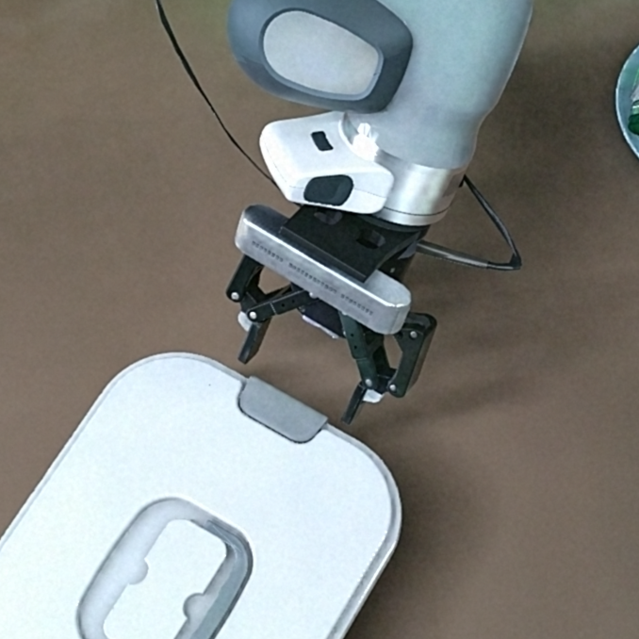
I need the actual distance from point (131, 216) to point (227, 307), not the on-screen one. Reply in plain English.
Close to 0.4 ft.
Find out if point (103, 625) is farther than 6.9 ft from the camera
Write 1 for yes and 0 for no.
0
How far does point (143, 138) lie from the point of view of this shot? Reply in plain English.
Somewhere near 4.5 ft.
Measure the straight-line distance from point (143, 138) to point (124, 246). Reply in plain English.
Straight line: 0.4 ft.
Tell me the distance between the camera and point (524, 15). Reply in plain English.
3.0 ft, roughly.
